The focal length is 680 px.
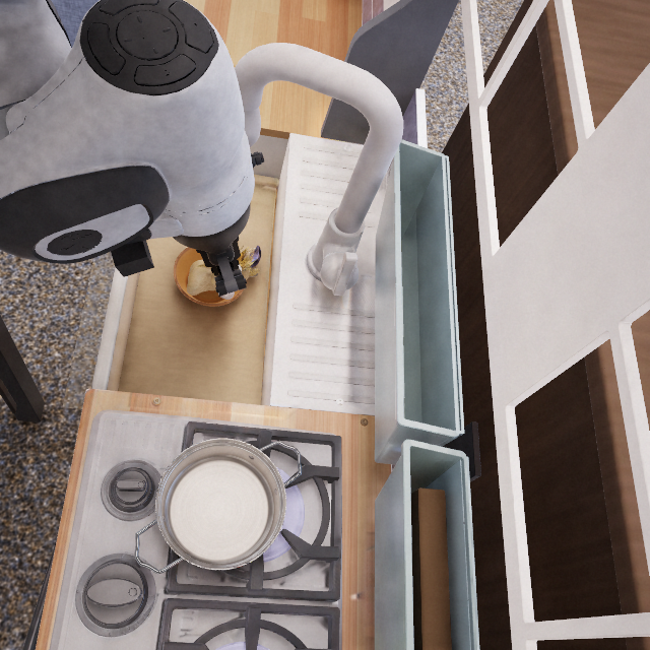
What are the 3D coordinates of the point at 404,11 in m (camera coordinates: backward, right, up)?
(-0.616, 0.072, 0.283)

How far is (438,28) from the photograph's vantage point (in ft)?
2.070

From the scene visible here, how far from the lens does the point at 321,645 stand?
0.534 meters

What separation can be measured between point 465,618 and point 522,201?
47.5 cm

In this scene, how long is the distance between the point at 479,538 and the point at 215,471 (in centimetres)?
34.9

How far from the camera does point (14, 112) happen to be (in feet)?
1.226

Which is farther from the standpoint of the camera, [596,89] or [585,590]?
[596,89]

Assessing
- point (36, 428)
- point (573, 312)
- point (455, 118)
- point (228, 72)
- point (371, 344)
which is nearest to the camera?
point (573, 312)

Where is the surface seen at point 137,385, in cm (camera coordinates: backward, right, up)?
(-69.9, -19.2, -6.2)

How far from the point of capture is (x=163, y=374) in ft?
2.330

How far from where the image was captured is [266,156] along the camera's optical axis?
803 millimetres

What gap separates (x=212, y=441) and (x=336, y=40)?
0.546 meters

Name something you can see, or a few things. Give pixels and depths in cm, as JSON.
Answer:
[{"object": "silver metal pot", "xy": [205, 493], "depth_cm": 54.7}, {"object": "stove knob", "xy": [133, 484], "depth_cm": 53.6}, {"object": "tap spout", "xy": [251, 65], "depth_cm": 49.0}, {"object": "tap lever", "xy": [335, 279], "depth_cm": 63.2}]

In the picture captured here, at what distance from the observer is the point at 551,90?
67.7 centimetres

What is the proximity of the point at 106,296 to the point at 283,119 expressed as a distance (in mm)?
582

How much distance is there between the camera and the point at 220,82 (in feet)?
1.237

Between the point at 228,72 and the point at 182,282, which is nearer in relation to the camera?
the point at 228,72

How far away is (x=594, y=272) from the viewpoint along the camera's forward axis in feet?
1.071
